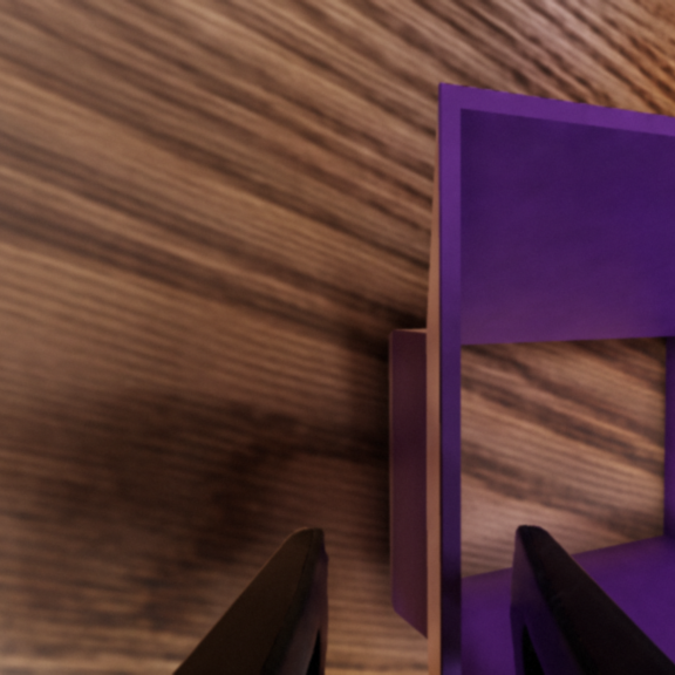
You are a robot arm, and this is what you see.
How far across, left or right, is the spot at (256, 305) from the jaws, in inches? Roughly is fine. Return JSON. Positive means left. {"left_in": 1}
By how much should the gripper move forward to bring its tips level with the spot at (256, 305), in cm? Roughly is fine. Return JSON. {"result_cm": 6}
